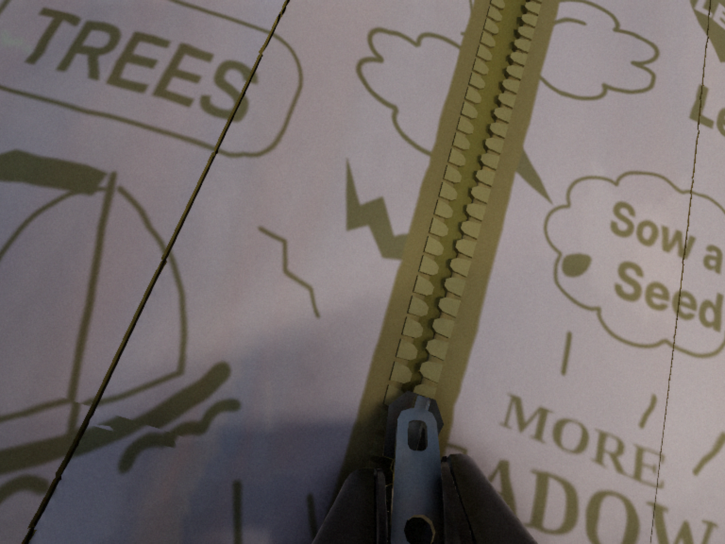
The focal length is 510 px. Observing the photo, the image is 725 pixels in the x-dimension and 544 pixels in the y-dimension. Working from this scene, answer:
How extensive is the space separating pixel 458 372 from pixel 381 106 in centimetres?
5.5

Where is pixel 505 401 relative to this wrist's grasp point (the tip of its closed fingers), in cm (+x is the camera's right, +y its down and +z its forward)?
(1.9, -1.2, 1.2)

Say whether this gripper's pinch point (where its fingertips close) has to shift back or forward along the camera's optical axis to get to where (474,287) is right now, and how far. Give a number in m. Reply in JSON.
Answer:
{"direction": "forward", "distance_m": 0.019}

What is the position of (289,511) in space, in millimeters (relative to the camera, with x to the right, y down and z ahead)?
(-11, 37, 79)

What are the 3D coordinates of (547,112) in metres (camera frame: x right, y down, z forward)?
(0.042, -0.036, 0.115)

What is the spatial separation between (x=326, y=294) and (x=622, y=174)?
0.071 meters

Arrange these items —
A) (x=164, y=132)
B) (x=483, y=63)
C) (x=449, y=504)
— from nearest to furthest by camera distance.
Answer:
(x=449, y=504), (x=164, y=132), (x=483, y=63)

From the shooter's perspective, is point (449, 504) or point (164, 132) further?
point (164, 132)

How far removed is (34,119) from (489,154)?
8.4cm

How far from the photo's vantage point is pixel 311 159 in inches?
3.73

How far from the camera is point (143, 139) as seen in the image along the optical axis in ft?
0.281

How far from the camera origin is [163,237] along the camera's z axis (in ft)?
0.265

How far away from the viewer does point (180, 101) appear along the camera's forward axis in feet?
0.292

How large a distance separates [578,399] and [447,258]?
0.117 ft

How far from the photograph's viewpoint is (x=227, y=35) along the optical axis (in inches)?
3.74

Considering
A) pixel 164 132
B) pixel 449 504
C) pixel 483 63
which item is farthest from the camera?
pixel 483 63

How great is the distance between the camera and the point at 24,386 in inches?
2.81

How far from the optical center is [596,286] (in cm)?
10.0

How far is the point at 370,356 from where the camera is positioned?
0.297 feet

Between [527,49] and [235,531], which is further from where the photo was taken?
[527,49]

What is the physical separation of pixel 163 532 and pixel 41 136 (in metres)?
0.064

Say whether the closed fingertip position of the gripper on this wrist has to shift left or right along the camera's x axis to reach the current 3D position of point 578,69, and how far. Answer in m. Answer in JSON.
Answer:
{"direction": "right", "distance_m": 0.044}

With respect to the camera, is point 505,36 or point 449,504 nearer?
point 449,504

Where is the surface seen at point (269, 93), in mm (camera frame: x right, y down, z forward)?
(-17, -32, 94)

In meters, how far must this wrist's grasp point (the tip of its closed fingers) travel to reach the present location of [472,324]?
0.034

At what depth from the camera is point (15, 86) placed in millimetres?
88

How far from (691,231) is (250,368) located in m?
0.093
